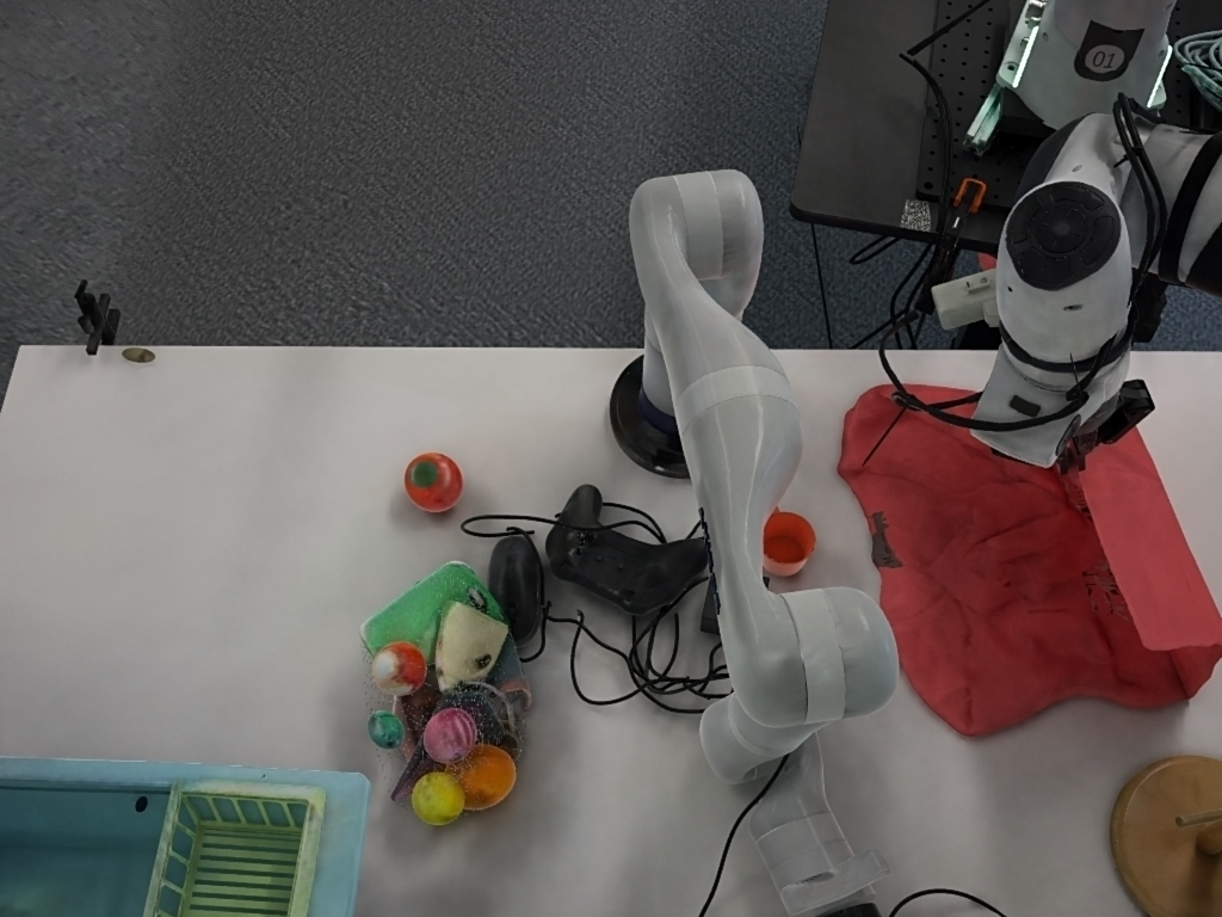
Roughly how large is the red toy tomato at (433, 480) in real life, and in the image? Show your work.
Real size ~ 6.1 cm
Opposite edges: (433, 452), (433, 512)
Size in the image = 512 - 452 = 60 px
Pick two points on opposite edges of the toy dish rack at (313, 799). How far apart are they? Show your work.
Real size ~ 13.1 cm
Opposite edges: (158, 846), (317, 857)
Size in the image = sqrt((317 - 158)**2 + (857 - 846)**2) = 159 px
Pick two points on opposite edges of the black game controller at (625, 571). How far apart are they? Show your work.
Real size ~ 14.2 cm
Opposite edges: (549, 564), (693, 579)
Size in the image = sqrt((693 - 549)**2 + (579 - 564)**2) = 145 px
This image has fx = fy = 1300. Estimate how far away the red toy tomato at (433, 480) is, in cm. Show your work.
Distance = focal length * real size / size in the image = 1300 * 6.1 / 60 = 132.2 cm
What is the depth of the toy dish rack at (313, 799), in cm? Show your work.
Distance = focal length * real size / size in the image = 1300 * 13.1 / 159 = 107.1 cm
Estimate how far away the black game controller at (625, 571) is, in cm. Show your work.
Distance = focal length * real size / size in the image = 1300 * 14.2 / 145 = 127.3 cm
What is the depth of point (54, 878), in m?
1.160
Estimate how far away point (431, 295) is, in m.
2.404
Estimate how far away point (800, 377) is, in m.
1.427
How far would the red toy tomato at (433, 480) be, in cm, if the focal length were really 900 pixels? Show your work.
Distance = focal length * real size / size in the image = 900 * 6.1 / 60 = 91.5 cm
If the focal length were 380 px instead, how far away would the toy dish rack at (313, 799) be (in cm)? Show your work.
Distance = focal length * real size / size in the image = 380 * 13.1 / 159 = 31.3 cm
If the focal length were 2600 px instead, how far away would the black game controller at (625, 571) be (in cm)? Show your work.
Distance = focal length * real size / size in the image = 2600 * 14.2 / 145 = 254.6 cm
